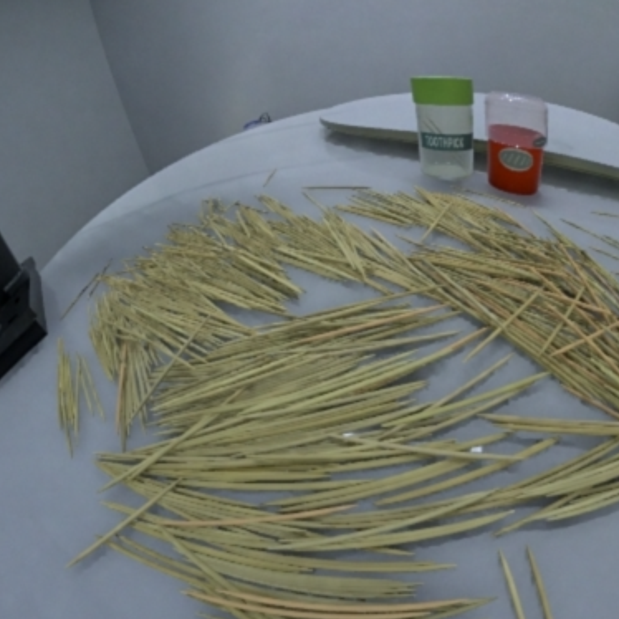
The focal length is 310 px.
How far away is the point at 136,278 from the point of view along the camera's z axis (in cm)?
18.9

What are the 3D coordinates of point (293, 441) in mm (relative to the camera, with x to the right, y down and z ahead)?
(-4, 40, 88)

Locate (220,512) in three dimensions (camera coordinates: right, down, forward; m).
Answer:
(-0.024, 0.057, 0.071)

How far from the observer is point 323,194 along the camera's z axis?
0.232 meters

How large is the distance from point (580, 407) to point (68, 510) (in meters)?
0.187

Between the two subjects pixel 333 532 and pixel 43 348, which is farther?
pixel 43 348

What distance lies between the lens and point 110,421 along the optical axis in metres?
0.105

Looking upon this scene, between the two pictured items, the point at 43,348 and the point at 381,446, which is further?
the point at 43,348

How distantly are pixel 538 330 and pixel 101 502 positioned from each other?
169 mm

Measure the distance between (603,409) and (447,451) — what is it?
0.061 meters

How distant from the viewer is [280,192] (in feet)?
0.835

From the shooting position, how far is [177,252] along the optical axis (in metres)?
0.193

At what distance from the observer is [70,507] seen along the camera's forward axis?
0.075 m

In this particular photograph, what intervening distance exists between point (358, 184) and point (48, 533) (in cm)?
29.0

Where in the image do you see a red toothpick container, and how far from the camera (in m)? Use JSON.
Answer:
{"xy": [518, 163], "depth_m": 0.166}

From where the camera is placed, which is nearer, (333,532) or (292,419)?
(333,532)

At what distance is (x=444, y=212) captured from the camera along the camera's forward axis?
16.5 centimetres

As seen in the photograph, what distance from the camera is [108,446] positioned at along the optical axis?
0.096 meters

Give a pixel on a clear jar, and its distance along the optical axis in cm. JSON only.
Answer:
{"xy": [444, 149], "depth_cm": 19.9}
